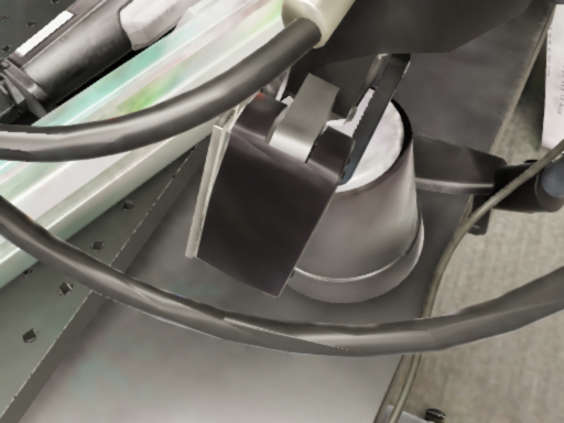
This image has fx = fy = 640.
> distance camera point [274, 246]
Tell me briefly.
Estimated at 6.5 in.
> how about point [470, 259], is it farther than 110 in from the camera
No.
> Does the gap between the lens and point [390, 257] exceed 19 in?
No.
